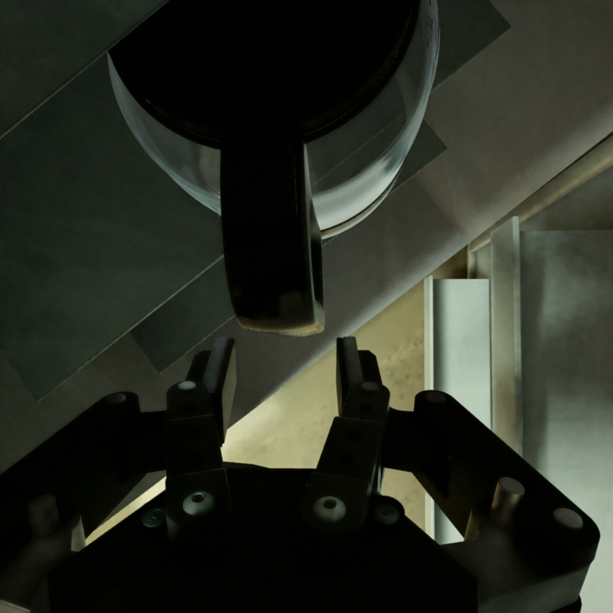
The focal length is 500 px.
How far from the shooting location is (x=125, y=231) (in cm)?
34.0

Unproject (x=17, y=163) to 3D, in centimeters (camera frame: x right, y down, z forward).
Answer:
(-20.1, -10.0, 35.0)

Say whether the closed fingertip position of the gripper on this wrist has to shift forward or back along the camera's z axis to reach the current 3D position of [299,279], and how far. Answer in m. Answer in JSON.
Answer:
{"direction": "back", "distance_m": 0.019}

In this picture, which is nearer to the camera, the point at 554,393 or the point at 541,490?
the point at 541,490

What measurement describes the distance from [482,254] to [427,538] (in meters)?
0.645

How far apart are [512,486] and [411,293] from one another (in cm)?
67.3

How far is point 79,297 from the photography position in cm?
34.1

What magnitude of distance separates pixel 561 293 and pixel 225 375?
0.271m

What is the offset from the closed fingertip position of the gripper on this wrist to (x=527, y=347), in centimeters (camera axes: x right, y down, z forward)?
(15.9, 0.8, 14.7)

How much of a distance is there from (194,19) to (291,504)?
0.161 m

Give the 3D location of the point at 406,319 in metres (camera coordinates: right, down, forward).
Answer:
(0.152, 0.020, 0.765)

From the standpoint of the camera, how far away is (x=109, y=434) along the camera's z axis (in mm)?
133

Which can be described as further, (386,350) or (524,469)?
(386,350)

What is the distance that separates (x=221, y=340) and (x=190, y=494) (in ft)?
0.303

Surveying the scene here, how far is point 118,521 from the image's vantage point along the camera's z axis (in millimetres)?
792

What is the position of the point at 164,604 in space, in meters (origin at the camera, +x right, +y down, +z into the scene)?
(-0.017, 0.036, 0.060)

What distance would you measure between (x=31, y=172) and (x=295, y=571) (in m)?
0.348

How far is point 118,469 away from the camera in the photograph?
14.4cm

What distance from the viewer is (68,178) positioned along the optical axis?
346mm

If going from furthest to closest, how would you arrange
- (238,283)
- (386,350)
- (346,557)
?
(386,350), (238,283), (346,557)

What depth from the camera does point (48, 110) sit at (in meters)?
0.350

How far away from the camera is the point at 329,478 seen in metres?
0.102

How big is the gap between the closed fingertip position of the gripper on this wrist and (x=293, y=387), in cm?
59.0

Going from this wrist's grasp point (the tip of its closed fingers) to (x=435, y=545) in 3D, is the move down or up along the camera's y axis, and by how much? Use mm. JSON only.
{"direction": "down", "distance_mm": 28}

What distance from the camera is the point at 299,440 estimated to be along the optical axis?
30.39 inches

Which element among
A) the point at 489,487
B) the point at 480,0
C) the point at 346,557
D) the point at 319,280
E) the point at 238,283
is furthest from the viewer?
the point at 480,0

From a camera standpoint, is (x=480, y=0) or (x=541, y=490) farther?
(x=480, y=0)
